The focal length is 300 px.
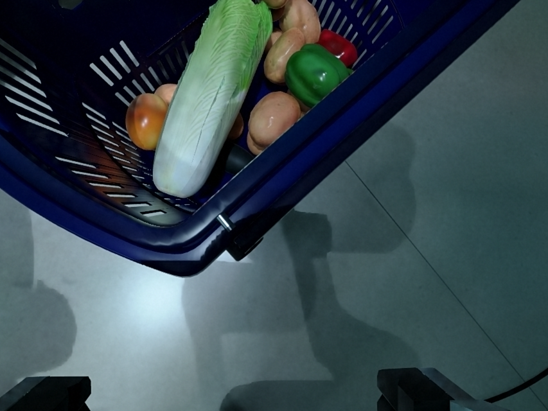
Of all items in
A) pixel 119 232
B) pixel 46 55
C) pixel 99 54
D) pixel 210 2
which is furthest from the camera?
pixel 210 2

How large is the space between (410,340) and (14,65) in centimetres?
85.5

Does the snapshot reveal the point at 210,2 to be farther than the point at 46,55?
Yes

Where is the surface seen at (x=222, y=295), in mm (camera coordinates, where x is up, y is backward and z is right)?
(-155, -512, -90)

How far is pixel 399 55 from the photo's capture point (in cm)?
19.8

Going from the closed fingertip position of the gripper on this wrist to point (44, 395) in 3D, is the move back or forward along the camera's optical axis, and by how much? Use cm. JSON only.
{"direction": "back", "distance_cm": 1.8}

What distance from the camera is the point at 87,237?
164mm

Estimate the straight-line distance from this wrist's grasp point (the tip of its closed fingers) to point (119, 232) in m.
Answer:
0.122

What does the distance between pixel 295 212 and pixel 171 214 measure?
298 mm

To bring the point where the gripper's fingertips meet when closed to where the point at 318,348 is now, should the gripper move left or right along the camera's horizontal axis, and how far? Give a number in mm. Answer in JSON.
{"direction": "right", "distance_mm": 86}

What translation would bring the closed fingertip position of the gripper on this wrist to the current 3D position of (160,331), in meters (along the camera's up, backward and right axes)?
(-0.161, -0.412, -0.183)

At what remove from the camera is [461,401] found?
0.229 ft

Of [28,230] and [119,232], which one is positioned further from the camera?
[28,230]

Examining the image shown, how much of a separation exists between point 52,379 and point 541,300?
0.747 meters

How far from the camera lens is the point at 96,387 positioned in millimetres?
476

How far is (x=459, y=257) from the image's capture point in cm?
56.5

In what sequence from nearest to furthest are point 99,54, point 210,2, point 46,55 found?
point 46,55 < point 99,54 < point 210,2

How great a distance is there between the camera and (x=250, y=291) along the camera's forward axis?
1.699ft

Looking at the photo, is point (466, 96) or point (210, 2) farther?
point (466, 96)

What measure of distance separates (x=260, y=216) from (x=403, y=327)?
484 mm

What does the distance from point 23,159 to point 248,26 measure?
0.318 m

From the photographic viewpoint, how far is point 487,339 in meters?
0.558

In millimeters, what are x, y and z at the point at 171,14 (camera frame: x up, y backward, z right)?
(247, -378, -133)

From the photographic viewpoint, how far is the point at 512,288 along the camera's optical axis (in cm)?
57.1

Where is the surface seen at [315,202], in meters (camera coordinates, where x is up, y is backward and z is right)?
(0.005, -0.544, 0.072)

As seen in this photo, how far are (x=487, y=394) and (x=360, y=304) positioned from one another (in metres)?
0.270

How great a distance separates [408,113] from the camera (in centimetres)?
57.8
